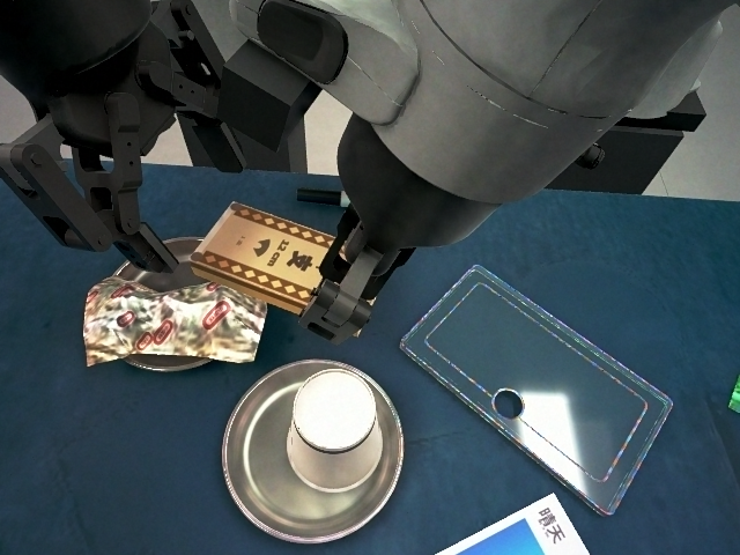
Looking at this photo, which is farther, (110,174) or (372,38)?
(110,174)

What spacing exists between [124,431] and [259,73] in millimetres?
336

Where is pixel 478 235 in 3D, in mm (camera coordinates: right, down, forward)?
(112, -44, 526)

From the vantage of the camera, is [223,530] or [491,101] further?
[223,530]

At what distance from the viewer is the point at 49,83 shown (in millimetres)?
215

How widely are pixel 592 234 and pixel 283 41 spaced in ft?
1.496

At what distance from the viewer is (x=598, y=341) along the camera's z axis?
466 mm

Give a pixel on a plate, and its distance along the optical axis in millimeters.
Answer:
(244, 448), 394 millimeters

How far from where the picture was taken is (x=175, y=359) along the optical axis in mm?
432

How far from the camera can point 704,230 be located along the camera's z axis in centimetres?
54.7

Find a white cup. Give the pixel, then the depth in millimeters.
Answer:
(331, 430), 326 millimeters

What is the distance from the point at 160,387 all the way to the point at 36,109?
0.837 ft

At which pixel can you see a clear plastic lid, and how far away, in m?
(565,434), 0.407 m

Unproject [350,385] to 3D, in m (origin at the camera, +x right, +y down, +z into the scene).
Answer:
(-0.013, 0.073, 0.343)

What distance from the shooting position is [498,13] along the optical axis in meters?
0.125

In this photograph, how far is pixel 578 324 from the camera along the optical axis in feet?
1.558

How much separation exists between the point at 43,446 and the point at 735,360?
59.1cm

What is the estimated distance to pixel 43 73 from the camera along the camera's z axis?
0.211 m

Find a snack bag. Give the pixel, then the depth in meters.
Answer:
[113, 333], 0.402 meters

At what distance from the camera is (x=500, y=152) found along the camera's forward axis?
0.507ft

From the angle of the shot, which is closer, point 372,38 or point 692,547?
point 372,38
